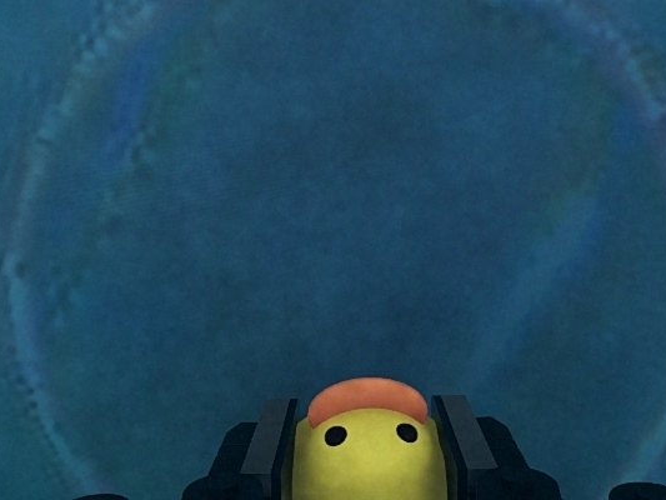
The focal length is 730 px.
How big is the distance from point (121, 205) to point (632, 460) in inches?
7.10

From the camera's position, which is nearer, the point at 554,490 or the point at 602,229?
the point at 554,490

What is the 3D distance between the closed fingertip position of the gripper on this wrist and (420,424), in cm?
1.8

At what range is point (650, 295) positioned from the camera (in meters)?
0.225

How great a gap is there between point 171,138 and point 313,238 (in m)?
0.052

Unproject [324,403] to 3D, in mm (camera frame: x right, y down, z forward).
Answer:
(-2, 29, 138)

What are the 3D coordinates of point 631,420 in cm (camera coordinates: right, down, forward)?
(9.5, 5.4, 23.1)

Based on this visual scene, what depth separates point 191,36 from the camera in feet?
0.717

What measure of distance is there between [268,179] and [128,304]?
5.9cm

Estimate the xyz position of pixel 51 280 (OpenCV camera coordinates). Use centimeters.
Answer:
(-8.7, 1.0, 23.1)

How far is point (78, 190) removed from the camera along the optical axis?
22.6 cm

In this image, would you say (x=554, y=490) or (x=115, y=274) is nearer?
(x=554, y=490)

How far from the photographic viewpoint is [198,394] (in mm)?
234

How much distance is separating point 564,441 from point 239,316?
4.37 inches

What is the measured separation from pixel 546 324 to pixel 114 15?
0.527ft

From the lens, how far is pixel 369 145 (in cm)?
22.2

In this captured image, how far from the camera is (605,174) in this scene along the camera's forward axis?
0.220m

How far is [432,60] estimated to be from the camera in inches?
8.56

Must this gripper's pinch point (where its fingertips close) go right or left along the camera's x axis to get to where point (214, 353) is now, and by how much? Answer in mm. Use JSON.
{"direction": "left", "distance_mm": 44}

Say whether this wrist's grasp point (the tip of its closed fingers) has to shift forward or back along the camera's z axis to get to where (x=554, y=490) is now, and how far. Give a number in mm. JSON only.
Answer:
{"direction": "back", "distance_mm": 42}

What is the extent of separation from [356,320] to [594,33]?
112 millimetres

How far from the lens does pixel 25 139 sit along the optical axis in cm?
22.4

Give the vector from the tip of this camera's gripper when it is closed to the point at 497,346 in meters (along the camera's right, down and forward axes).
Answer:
(0.045, -0.011, 0.080)

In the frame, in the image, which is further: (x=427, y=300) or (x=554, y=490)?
(x=427, y=300)

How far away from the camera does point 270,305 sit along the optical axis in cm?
23.0
